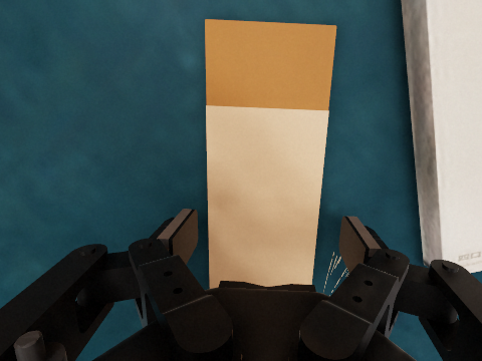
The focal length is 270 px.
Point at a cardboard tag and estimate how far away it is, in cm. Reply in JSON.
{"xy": [260, 75], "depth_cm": 14.3}
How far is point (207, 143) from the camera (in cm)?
15.2
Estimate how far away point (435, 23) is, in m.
0.12
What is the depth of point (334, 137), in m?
0.15
